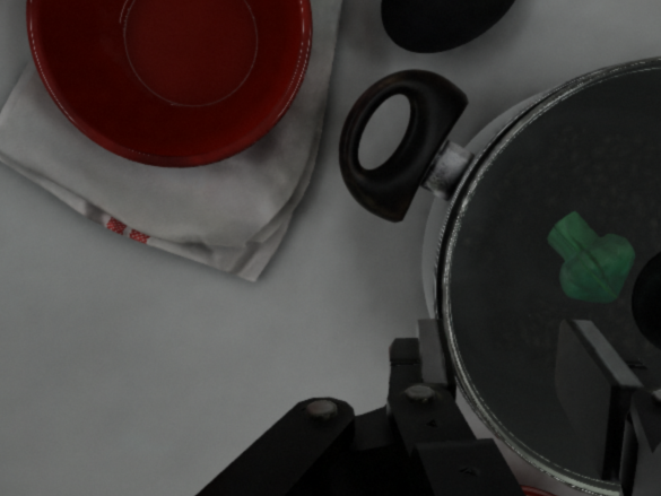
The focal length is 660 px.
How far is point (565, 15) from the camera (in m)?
0.441
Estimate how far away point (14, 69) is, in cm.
44.2
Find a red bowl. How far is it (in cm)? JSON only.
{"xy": [199, 35], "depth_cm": 42.7}
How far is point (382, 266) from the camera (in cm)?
46.6
